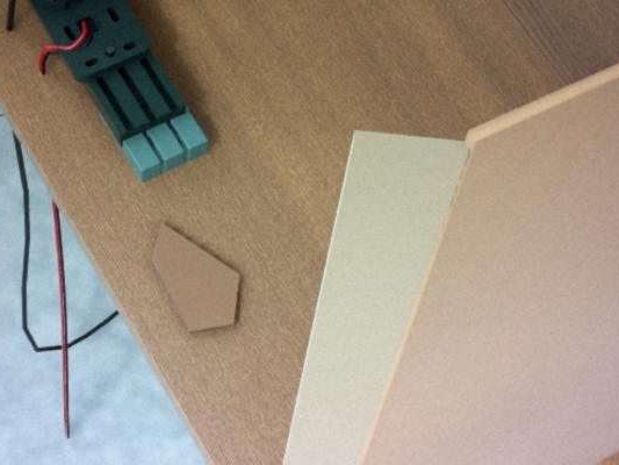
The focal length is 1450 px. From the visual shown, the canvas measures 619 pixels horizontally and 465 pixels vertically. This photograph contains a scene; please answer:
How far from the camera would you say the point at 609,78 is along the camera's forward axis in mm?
471

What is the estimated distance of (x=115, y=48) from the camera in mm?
1189

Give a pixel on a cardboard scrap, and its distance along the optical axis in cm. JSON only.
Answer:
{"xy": [204, 286], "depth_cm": 113.0}

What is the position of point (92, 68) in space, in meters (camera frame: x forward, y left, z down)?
(1.178, 0.177, -0.134)

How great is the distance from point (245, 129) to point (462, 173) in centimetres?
74.4

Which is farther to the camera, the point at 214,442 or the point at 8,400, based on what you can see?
the point at 8,400

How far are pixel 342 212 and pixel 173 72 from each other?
0.751 metres

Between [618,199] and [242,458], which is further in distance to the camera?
[242,458]

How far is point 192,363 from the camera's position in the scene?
1.105m

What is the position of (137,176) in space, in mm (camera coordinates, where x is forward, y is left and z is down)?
(1175, 140, -46)

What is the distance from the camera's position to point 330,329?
58.8cm

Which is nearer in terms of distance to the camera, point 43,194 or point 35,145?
point 35,145

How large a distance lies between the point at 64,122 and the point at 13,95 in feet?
0.166

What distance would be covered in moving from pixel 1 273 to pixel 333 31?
83.5cm

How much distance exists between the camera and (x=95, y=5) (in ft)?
3.963

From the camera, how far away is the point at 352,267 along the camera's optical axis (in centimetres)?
53.8

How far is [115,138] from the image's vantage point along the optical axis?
118.7cm

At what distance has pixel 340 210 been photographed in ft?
1.642
